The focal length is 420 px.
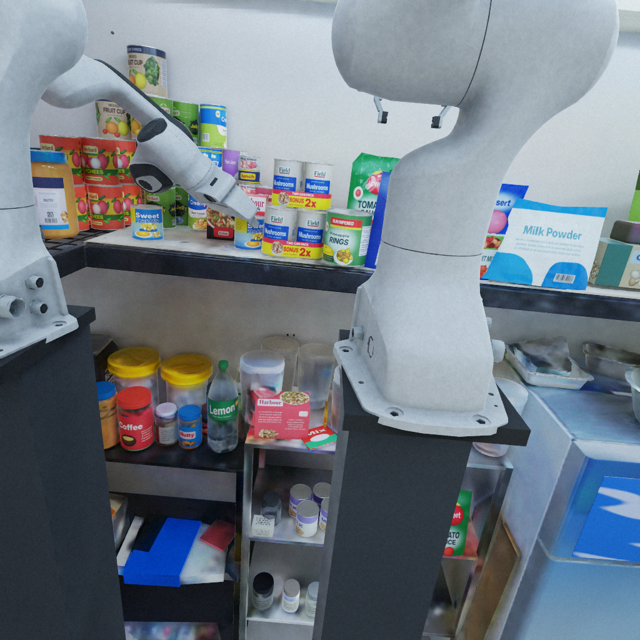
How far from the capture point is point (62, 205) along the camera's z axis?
0.968 metres

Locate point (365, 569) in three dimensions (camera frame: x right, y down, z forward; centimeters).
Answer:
(6.0, 32.4, 55.1)

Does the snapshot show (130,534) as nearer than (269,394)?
No

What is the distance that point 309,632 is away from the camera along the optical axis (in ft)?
5.923

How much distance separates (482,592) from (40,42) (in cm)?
168.3

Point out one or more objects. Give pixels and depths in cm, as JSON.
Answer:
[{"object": "brown board", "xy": [503, 565], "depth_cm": 125.5}, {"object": "food carton", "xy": [282, 409], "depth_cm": 122.7}, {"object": "blue folder", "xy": [175, 535], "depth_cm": 152.7}, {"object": "large green pineapple can", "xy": [344, 239], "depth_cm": 95.4}, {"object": "jar", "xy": [140, 356], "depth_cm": 144.3}]

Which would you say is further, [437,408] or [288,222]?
[288,222]

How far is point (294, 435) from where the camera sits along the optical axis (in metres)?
1.264

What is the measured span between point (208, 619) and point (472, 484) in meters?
1.224

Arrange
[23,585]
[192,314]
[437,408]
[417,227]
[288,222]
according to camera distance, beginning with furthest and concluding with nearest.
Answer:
1. [192,314]
2. [288,222]
3. [23,585]
4. [417,227]
5. [437,408]

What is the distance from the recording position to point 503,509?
1319 millimetres

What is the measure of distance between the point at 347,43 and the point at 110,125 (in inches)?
41.57

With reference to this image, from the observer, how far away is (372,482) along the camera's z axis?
1.640 ft

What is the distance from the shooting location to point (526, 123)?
0.382m

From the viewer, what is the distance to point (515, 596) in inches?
47.68

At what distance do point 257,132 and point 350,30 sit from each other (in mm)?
975

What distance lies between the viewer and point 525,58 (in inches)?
14.05

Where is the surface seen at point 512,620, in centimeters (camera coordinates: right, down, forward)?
(54.9, 86.0, 121.1)
